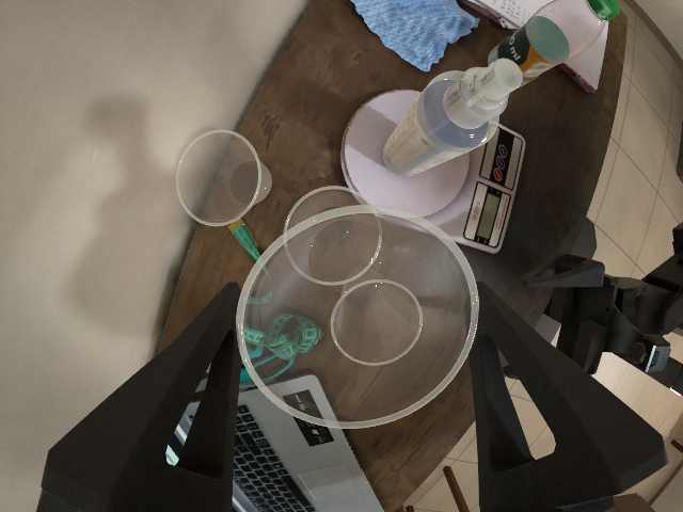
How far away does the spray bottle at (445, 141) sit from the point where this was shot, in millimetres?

157

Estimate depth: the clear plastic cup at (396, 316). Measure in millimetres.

156

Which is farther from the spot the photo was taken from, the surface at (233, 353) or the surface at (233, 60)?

surface at (233, 60)

